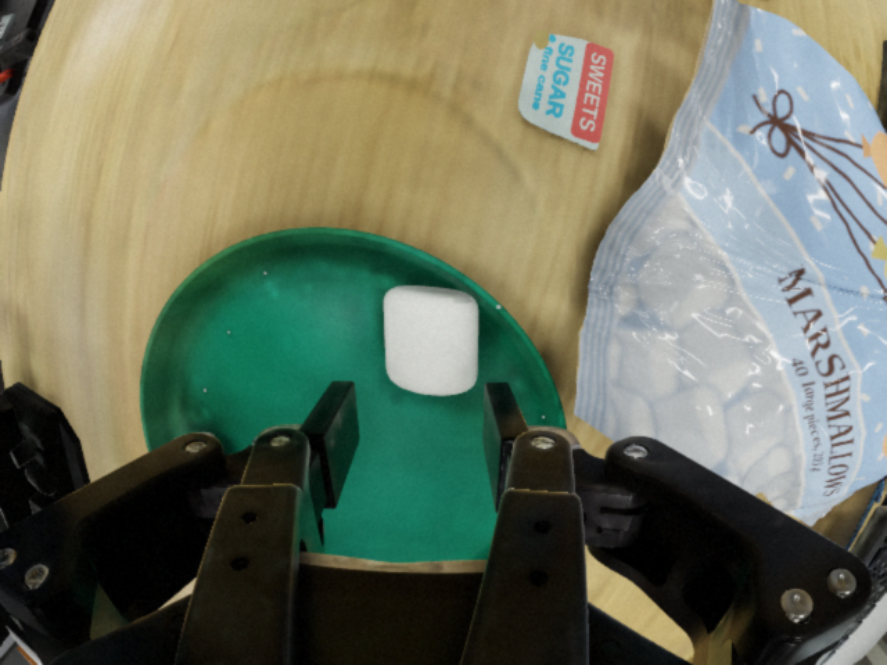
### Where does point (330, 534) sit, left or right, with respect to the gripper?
left

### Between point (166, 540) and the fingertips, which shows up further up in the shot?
The fingertips are further up in the shot.

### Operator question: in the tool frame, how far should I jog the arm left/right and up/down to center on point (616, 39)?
It's 7.7 centimeters to the right and 14.0 centimeters up.

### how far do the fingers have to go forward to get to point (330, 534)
Roughly 2.7 centimeters.

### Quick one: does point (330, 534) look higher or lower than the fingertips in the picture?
Point (330, 534) is lower in the picture.

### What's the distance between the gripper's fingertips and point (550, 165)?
approx 9.8 centimeters

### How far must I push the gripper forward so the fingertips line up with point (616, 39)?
3.0 centimeters ahead.

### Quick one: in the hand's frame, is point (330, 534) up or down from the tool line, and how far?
Approximately 8.2 centimeters down.

